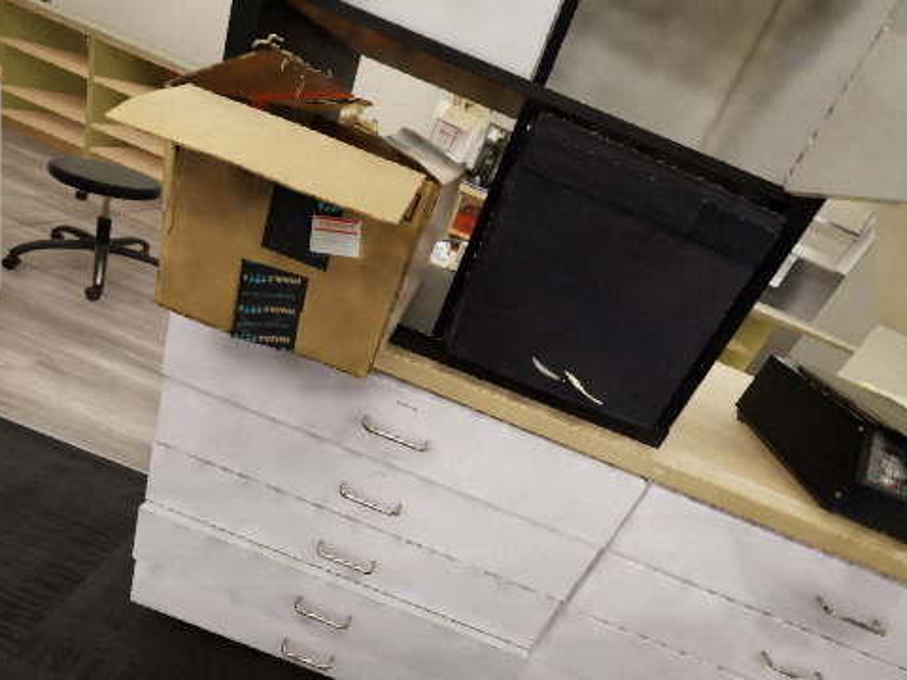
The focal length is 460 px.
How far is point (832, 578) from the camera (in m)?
0.725
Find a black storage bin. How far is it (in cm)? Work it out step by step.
Location: (543, 286)
Edge pixels: (560, 398), (661, 162)
Size in pixels = √((661 − 560)² + (398 − 162)²) = 257 px
Real size ≈ 32.7 cm
Distance = focal length × real size ÷ size in pixels = 460 × 32.7 ÷ 257 = 58.5 cm
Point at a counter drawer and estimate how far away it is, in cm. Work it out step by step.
Location: (480, 529)
Edge pixels: (158, 406), (581, 575)
Size in pixels = √((581 − 158)² + (575 − 406)²) = 456 px
Real size ≈ 76.0 cm
Distance = focal length × real size ÷ size in pixels = 460 × 76.0 ÷ 456 = 76.7 cm
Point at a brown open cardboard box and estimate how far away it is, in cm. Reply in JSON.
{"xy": [291, 186], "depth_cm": 33.8}
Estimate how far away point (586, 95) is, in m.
0.878
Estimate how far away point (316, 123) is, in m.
0.771
